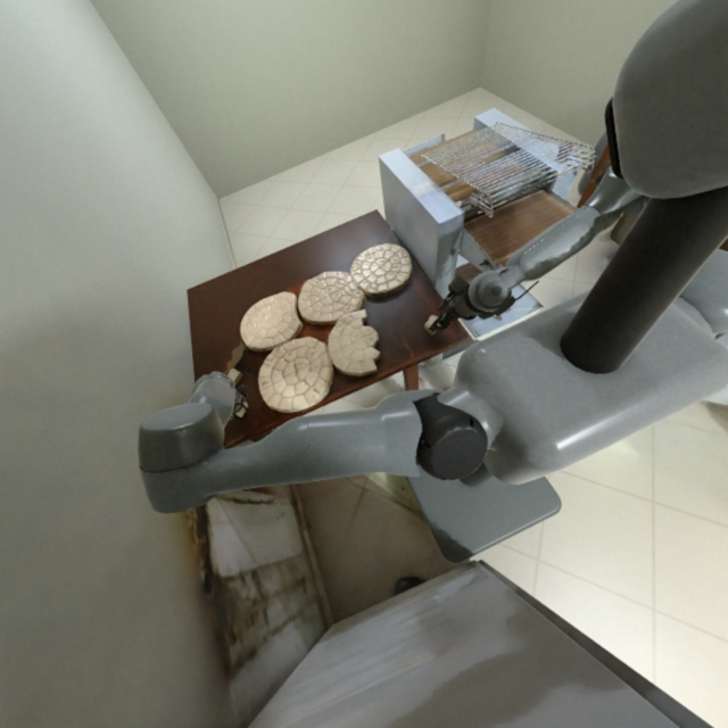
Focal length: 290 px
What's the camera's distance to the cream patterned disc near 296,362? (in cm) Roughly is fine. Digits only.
104
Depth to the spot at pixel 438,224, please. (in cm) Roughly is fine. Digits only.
92
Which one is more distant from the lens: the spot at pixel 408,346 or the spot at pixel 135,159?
spot at pixel 135,159
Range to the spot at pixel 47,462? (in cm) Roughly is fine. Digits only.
55
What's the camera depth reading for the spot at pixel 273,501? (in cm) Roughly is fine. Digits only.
136
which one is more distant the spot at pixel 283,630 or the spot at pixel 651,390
spot at pixel 283,630
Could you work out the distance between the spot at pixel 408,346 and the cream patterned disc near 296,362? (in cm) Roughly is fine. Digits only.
41
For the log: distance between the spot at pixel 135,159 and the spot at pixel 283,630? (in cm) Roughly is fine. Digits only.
236
